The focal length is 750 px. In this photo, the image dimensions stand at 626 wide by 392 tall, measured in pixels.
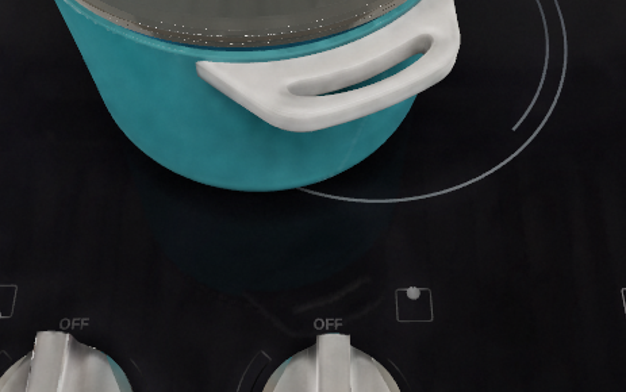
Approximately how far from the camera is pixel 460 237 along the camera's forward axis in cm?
23.6

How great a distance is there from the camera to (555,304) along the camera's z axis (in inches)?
8.90

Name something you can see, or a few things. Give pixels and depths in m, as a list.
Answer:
- stove knob [331,380]: 0.194 m

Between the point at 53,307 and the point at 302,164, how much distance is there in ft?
0.282

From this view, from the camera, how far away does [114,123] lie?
0.253 metres

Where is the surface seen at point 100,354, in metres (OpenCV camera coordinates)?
(-0.060, 0.045, 0.211)

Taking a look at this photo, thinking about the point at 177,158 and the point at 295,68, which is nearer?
the point at 295,68

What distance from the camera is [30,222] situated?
236mm

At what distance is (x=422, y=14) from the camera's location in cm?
17.5

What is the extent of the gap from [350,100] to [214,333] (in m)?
0.094

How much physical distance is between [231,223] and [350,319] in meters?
0.048

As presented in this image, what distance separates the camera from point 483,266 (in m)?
0.231

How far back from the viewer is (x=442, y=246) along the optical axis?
234 mm

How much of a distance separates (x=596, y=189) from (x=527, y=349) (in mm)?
60

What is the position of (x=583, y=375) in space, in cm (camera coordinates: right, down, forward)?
(7.8, 5.2, 21.7)

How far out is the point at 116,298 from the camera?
225 millimetres
